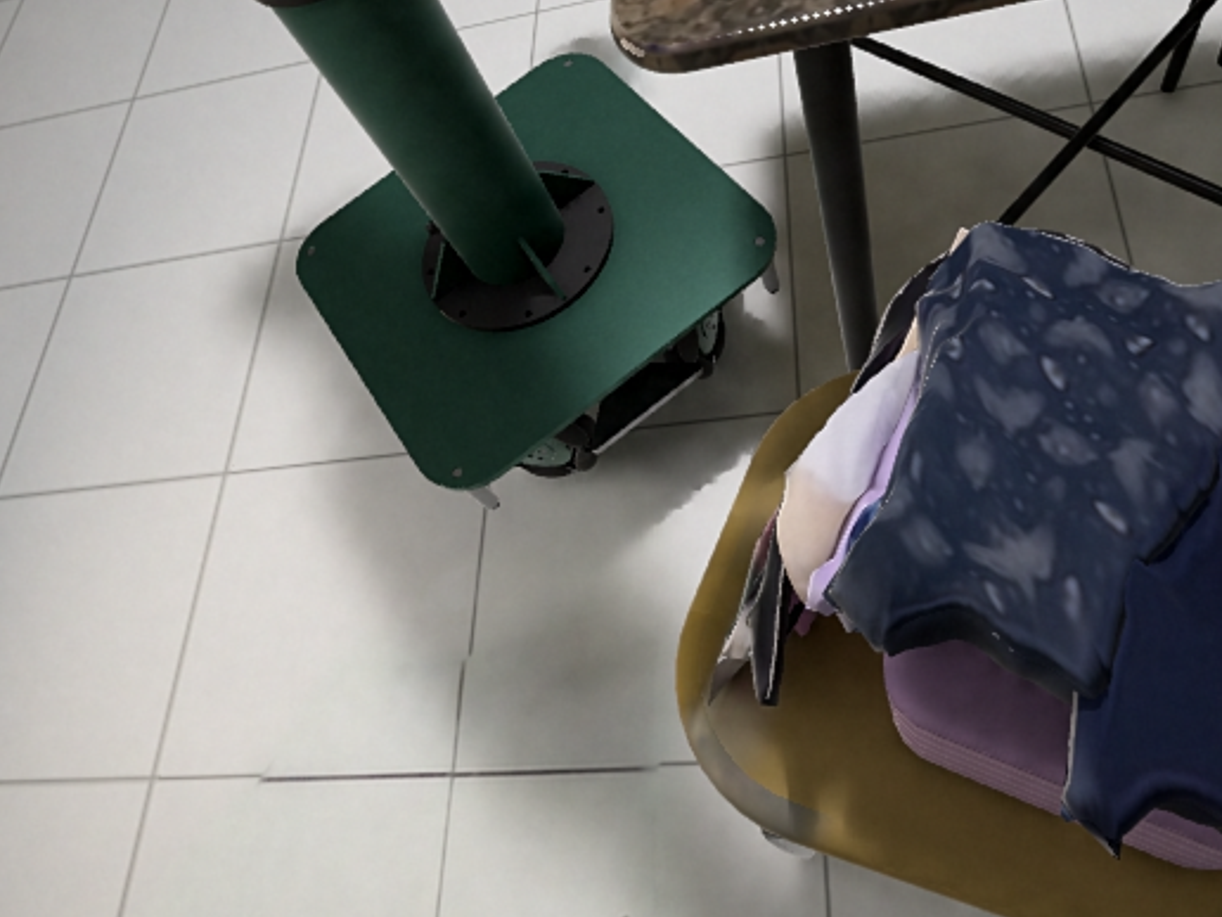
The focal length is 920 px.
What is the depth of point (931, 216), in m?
1.307
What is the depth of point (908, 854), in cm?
52.8
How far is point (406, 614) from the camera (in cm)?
123.8
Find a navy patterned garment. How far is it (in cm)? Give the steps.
Position in the image: (1062, 411)
Endpoints: (909, 418), (1195, 511)
Apparent size = √((1195 − 909)² + (511 − 418)²) = 301 px
Actual size ≈ 11.4 cm
Distance = focal length × actual size ÷ apparent size = 920 × 11.4 ÷ 301 = 34.8 cm
